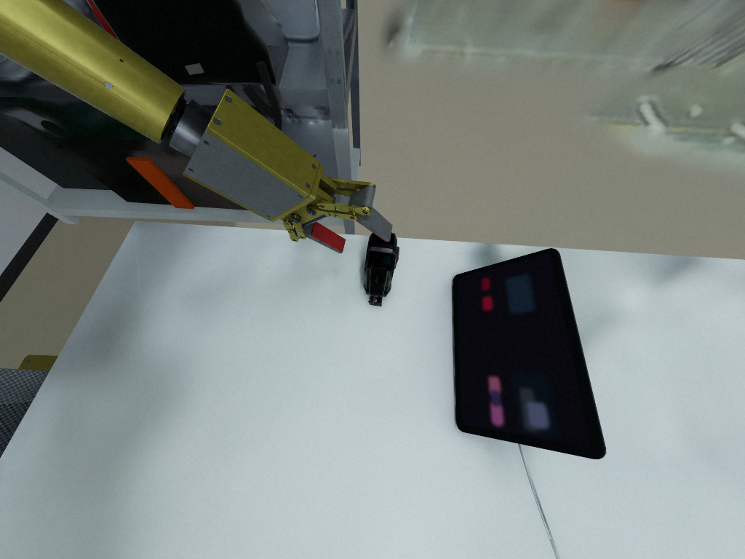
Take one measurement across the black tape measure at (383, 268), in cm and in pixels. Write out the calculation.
True span: about 4.3 cm
Edge pixels: (364, 266), (394, 270)
Apparent span = sqrt((394 - 364)^2 + (270 - 266)^2) = 30 px
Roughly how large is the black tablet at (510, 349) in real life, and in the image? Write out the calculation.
True span: about 22.6 cm
Edge pixels: (490, 265), (533, 446)
Apparent span = sqrt((533 - 490)^2 + (446 - 265)^2) = 186 px
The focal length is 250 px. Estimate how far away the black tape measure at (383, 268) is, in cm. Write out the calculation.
Distance from the camera = focal length * true span / apparent span = 250 * 4.3 / 30 = 35.8 cm
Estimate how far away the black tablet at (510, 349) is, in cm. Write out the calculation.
Distance from the camera = focal length * true span / apparent span = 250 * 22.6 / 186 = 30.4 cm
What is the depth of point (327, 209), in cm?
25.5
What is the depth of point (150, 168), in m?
1.013
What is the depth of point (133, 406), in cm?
33.3
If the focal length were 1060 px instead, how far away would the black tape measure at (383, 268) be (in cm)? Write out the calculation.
Distance from the camera = focal length * true span / apparent span = 1060 * 4.3 / 30 = 151.9 cm
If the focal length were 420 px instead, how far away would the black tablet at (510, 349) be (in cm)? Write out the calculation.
Distance from the camera = focal length * true span / apparent span = 420 * 22.6 / 186 = 51.0 cm
